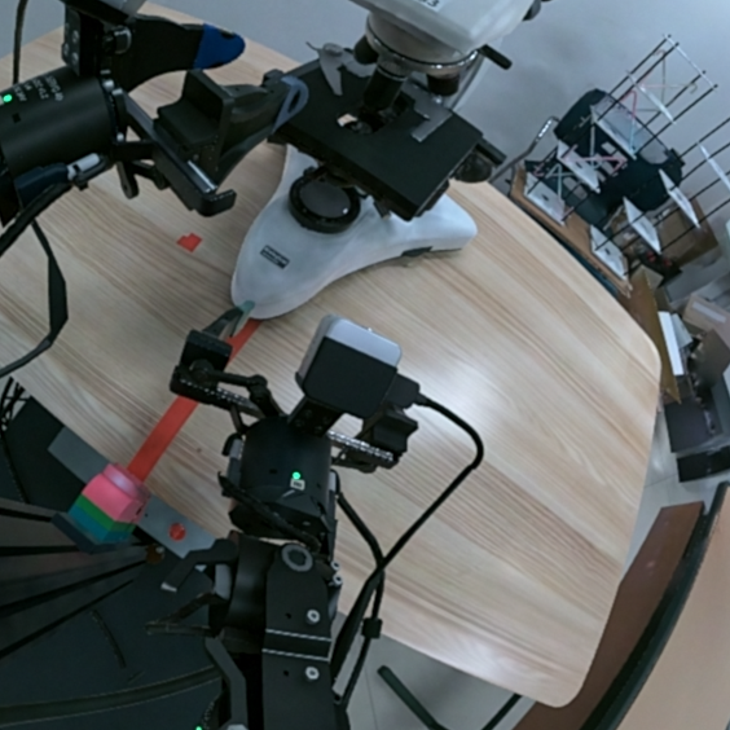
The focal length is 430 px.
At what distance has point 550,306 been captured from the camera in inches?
21.92

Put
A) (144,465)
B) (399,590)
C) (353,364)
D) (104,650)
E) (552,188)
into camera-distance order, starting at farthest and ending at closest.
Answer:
1. (552,188)
2. (104,650)
3. (399,590)
4. (144,465)
5. (353,364)

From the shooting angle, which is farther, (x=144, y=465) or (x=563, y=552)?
(x=563, y=552)

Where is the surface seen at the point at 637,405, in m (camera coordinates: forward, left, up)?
(0.566, -0.416, -0.051)

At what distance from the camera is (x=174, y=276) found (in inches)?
14.79

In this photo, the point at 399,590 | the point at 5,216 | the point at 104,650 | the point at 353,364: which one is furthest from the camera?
the point at 104,650

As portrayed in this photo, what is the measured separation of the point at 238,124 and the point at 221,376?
14.0cm

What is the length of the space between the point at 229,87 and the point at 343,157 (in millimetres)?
106

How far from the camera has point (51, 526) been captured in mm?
198

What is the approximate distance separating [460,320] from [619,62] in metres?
1.323

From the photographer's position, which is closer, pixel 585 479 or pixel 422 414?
pixel 422 414

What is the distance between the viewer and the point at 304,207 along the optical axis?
345mm

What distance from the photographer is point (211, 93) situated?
13.5cm

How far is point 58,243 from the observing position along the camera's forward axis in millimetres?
343

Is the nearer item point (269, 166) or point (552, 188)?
point (269, 166)

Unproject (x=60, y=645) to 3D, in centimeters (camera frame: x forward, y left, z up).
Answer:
(36.6, 39.3, -34.3)

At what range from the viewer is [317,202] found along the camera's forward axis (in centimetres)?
35.0

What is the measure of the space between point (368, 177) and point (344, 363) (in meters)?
0.121

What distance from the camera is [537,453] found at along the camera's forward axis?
0.455 m

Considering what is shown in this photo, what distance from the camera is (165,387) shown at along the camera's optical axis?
33.7cm

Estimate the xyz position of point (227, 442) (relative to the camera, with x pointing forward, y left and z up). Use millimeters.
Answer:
(242, 81, -44)

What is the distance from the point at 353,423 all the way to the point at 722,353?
1.934m

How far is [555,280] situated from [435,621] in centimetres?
48.5
